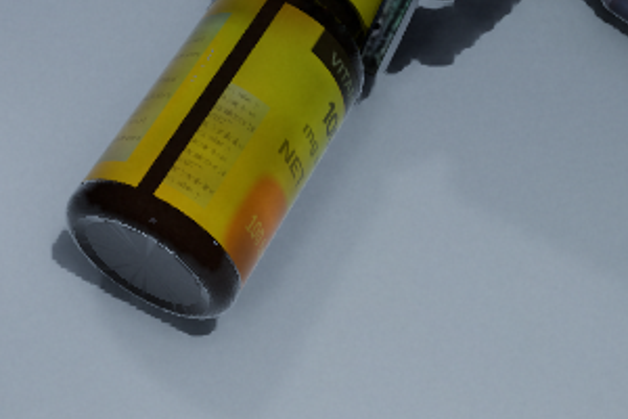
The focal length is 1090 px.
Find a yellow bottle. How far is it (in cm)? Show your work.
Position in the image: (222, 166)
Edge pixels: (148, 90), (305, 185)
Span in pixels = √((305 - 148)² + (185 - 90)²) = 184 px
Actual span ≈ 4.8 cm
Distance from the camera = focal length × actual span / span in pixels = 1090 × 4.8 / 184 = 28.4 cm
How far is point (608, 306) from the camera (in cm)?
31.4
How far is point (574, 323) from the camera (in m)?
0.31
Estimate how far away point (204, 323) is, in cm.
30.1
